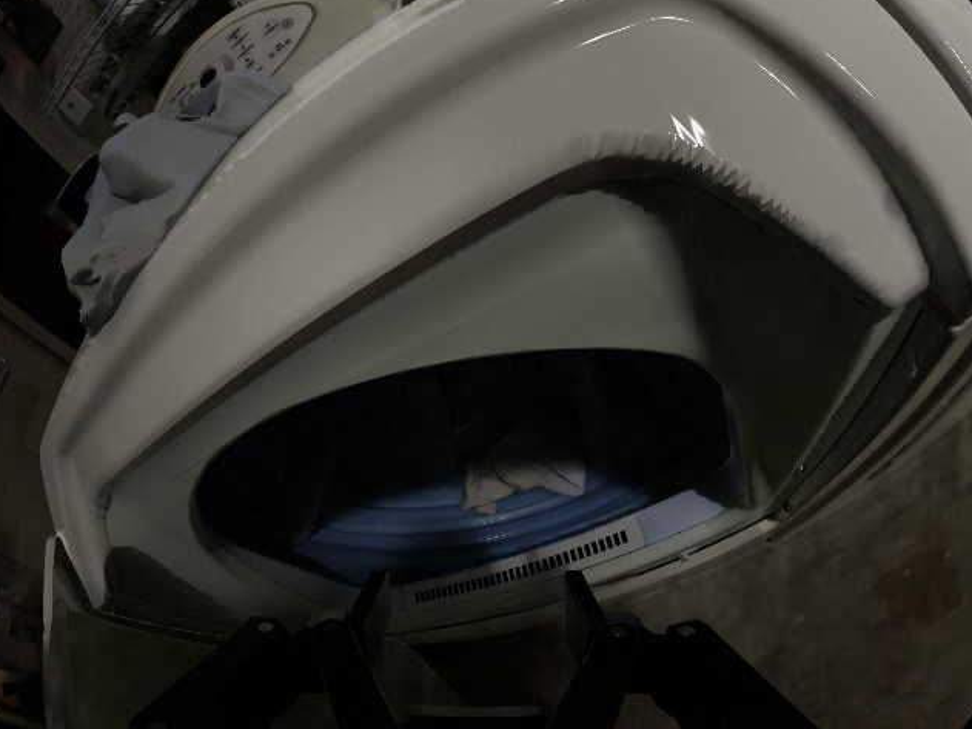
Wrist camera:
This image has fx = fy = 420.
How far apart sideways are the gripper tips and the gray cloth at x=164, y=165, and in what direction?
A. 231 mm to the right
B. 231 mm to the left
B
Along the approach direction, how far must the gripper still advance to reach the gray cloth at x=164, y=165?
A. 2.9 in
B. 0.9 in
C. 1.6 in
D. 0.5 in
A
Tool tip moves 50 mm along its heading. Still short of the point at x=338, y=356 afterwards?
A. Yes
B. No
B
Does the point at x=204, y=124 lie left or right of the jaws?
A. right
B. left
B
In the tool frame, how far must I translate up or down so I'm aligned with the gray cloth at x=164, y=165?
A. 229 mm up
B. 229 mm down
A
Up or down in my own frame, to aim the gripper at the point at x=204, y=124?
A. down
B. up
B
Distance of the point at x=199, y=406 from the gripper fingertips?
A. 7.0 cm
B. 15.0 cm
B
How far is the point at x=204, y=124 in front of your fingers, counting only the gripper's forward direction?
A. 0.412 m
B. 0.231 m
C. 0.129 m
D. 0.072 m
C
